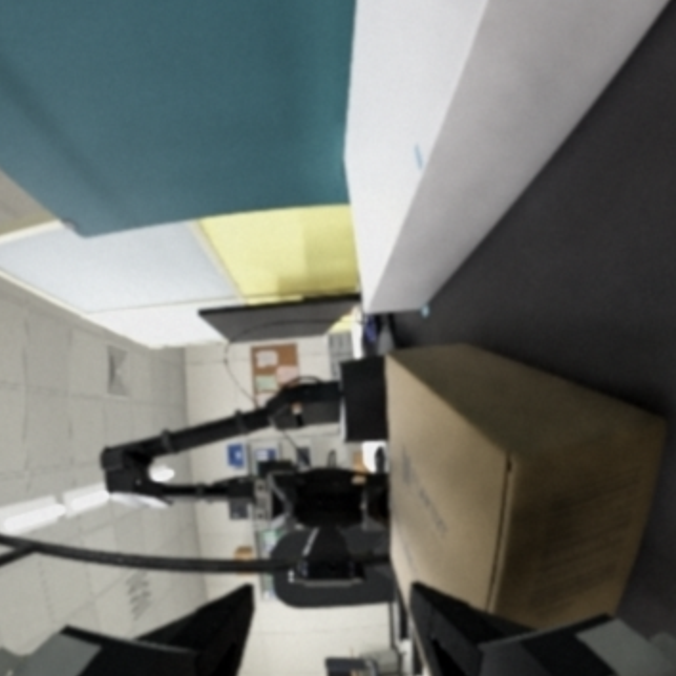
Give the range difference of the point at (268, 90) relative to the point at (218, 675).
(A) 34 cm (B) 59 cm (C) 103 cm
(A)

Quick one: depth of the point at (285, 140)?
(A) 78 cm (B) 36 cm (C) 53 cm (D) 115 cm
(C)

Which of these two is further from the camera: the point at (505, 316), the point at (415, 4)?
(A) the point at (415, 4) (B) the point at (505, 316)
(B)

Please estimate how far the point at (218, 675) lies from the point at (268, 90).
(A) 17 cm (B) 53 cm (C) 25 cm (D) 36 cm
(B)

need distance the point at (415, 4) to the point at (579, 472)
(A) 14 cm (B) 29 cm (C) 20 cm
(C)

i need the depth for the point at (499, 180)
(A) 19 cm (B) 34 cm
(A)

